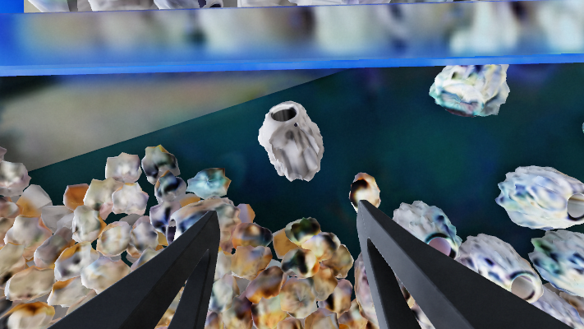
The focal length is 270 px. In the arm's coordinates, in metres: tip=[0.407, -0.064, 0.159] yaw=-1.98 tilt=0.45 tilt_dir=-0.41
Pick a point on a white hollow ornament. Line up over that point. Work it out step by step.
White hollow ornament: pixel (292, 157)
Going straight down, the gripper lands at: (288, 177)
Offset right in the image ≈ 0.002 m
Offset up in the image ≈ 0.020 m
Image right, in the arm's axes = (cos(yaw), sin(yaw)) = (cos(-1.98), sin(-1.98)) = (-0.398, -0.917)
Image up, in the arm's axes = (-sin(yaw), cos(yaw)) = (0.917, -0.398)
Move = offset right × image right + offset up × image up = 0.002 × (-0.398, -0.917) + 0.020 × (0.917, -0.398) = (0.018, -0.010) m
Goal = tip + move = (0.407, -0.064) + (0.018, -0.010) = (0.425, -0.074) m
Distance to move = √(0.018² + (-0.010)²) = 0.021 m
Lined up to begin with (within 0.02 m)? 0.021 ≥ 0.02, so no
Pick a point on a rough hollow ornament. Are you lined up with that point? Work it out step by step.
Rough hollow ornament: pixel (527, 187)
Going straight down, the gripper lands at: (288, 177)
Offset right in the image ≈ 0.152 m
Offset up in the image ≈ -0.005 m
Image right, in the arm's axes = (cos(yaw), sin(yaw)) = (cos(-1.98), sin(-1.98)) = (-0.398, -0.917)
Image up, in the arm's axes = (-sin(yaw), cos(yaw)) = (0.917, -0.398)
Move = offset right × image right + offset up × image up = 0.152 × (-0.398, -0.917) + (-0.005) × (0.917, -0.398) = (-0.065, -0.137) m
Goal = tip + move = (0.407, -0.064) + (-0.065, -0.137) = (0.342, -0.201) m
Distance to move = √((-0.065)² + (-0.137)²) = 0.152 m
Lined up (within 0.02 m)? 0.152 ≥ 0.02, so no
